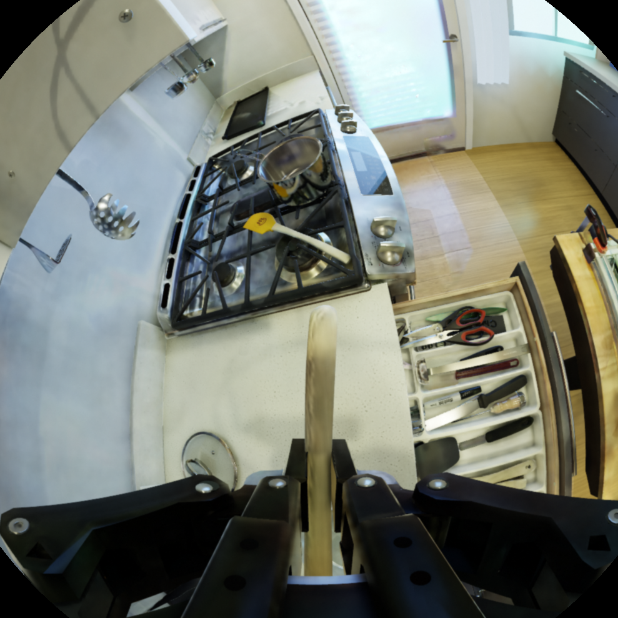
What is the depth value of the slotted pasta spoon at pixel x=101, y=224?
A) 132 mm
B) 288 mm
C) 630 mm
B
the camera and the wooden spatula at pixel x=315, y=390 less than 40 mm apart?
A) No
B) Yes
A
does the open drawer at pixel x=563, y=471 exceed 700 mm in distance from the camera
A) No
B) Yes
A
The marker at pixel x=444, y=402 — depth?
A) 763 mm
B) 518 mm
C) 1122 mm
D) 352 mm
B
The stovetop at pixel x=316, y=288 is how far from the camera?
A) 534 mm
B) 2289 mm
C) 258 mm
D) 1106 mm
A
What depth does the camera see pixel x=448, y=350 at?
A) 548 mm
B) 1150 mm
A
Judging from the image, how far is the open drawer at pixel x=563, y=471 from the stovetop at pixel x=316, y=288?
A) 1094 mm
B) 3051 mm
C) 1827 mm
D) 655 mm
D
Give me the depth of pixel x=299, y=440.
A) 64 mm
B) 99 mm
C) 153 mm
B
